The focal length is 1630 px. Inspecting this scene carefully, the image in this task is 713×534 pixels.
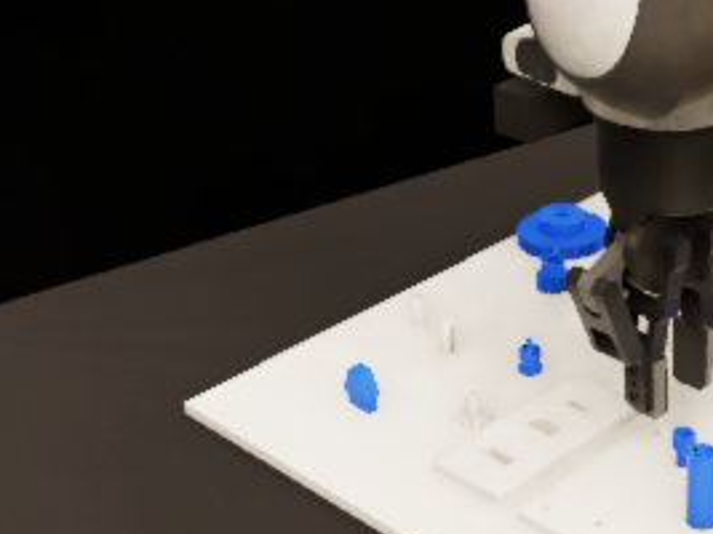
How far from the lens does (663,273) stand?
80.1 centimetres

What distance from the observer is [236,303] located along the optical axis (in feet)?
3.58

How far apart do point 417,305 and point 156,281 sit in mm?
203

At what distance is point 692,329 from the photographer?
33.65 inches

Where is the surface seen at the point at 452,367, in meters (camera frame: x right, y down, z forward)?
(0.058, 0.060, 0.983)

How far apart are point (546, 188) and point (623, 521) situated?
16.90 inches

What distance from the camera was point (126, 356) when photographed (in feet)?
3.42

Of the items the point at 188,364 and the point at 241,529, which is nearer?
the point at 241,529

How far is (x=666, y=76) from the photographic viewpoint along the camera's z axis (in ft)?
1.97

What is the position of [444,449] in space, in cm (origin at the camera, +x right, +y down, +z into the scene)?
(4.9, 10.1, 90.7)

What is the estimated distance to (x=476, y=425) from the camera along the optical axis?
0.92m

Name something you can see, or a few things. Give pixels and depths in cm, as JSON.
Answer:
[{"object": "larger blue peg", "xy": [698, 492], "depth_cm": 80.2}, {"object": "large blue gear", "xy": [540, 233], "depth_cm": 110.6}]

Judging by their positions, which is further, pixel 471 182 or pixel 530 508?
pixel 471 182

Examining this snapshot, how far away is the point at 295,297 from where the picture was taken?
1091 mm

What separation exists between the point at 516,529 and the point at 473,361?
0.551 ft

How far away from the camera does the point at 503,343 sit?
39.47 inches

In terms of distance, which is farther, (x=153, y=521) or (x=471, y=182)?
(x=471, y=182)

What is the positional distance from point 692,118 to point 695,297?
5.68 inches
